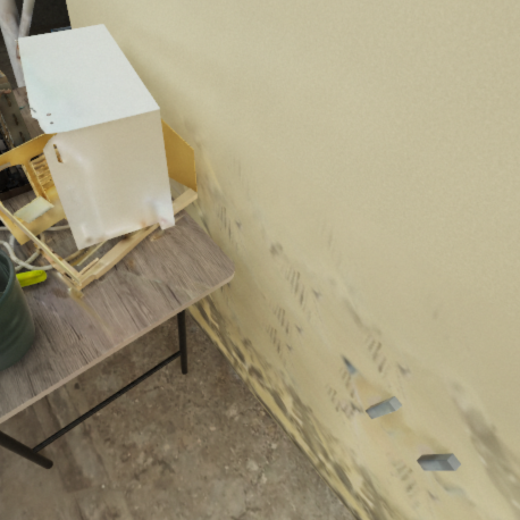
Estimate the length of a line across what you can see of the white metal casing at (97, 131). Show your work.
True size ≈ 19.9 cm
Edges: (45, 144), (160, 116)
Size in the image = √((160 - 45)² + (144 - 116)²) = 118 px
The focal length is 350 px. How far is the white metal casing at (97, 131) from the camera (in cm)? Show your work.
Depth = focal length · true size / size in the image = 350 · 19.9 / 118 = 59.0 cm
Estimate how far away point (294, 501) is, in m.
1.055
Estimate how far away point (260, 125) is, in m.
0.650
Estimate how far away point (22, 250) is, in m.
0.741
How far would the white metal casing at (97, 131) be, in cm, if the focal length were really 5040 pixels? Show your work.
Depth = focal length · true size / size in the image = 5040 · 19.9 / 118 = 850.0 cm
